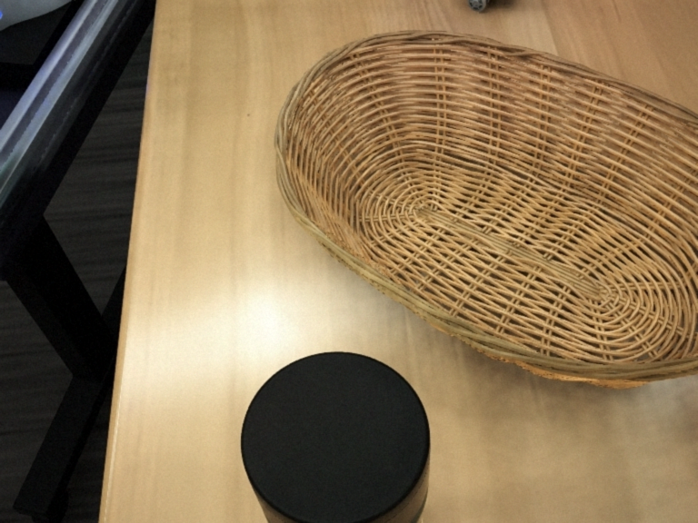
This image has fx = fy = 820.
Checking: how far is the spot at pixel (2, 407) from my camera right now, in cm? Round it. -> 149 centimetres.
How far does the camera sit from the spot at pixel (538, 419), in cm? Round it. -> 34 centimetres.
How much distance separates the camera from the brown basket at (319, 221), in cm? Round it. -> 36 centimetres.
